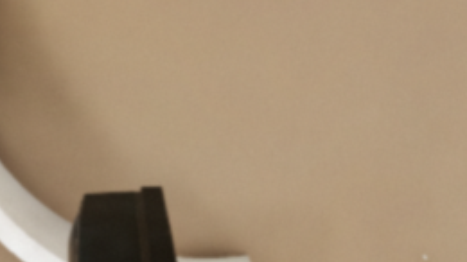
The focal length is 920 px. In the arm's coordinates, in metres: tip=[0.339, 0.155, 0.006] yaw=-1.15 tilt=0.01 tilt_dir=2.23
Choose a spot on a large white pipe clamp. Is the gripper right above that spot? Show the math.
Large white pipe clamp: pixel (35, 230)
Going straight down, the gripper lands at: (57, 89)
Offset right in the picture ≈ -0.006 m
Offset up in the picture ≈ -0.035 m
Picture right, in the arm's axes = (cos(yaw), sin(yaw)) = (cos(-1.15), sin(-1.15)) = (0.408, -0.913)
Picture up, in the arm's axes = (-sin(yaw), cos(yaw)) = (0.913, 0.408)
Move = offset right · picture right + offset up · picture up = -0.006 · (0.408, -0.913) + (-0.035) · (0.913, 0.408) = (-0.034, -0.009) m
Target = tip + move = (0.339, 0.155) + (-0.034, -0.009) = (0.305, 0.146) m
Distance to move = √((-0.034)² + (-0.009)²) = 0.035 m
Lined up (within 0.02 m)? 0.035 ≥ 0.02, so no
